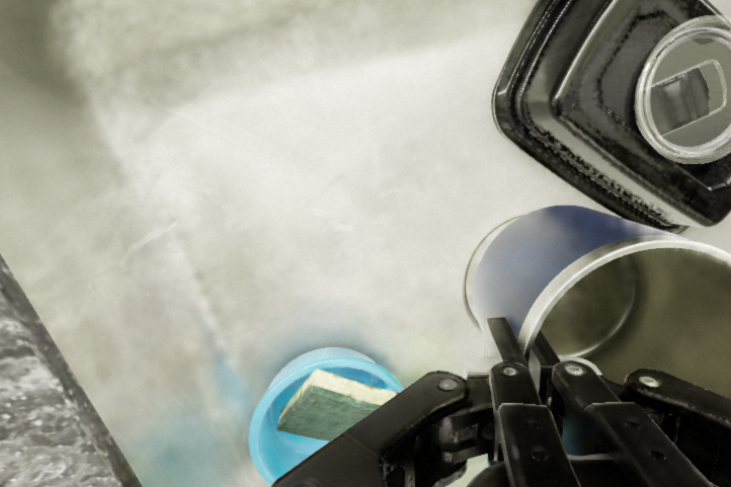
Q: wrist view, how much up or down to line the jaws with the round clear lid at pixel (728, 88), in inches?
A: up 4.0 in
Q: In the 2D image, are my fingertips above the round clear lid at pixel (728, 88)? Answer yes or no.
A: no
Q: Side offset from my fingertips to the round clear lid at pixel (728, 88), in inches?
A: right 6.8 in
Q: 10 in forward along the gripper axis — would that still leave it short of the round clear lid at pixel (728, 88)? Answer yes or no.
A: no
